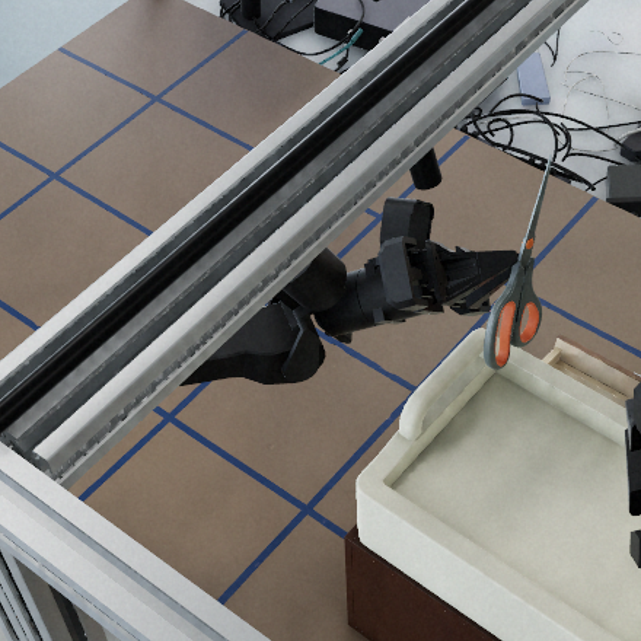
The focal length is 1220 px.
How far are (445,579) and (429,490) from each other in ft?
0.295

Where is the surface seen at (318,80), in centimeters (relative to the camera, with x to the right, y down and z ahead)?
(-0.4, -41.2, 211.7)

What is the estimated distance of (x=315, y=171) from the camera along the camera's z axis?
65.7cm

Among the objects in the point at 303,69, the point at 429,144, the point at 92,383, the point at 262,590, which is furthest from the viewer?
the point at 303,69

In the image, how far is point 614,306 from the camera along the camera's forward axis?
1762mm

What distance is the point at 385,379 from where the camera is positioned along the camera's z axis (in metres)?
1.690

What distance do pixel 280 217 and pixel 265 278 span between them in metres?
0.035

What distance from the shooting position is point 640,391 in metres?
0.934

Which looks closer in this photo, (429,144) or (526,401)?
(429,144)

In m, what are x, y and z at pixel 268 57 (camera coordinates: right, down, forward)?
(-0.091, -0.461, 2.164)

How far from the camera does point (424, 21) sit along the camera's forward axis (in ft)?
2.427

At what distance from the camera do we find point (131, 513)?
156.4 cm

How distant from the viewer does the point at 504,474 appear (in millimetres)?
1240

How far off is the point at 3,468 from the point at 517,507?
30.05 inches

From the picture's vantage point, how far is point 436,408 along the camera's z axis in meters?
1.265

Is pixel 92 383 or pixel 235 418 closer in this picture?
pixel 92 383

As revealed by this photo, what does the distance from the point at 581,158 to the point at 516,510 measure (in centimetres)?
102.0
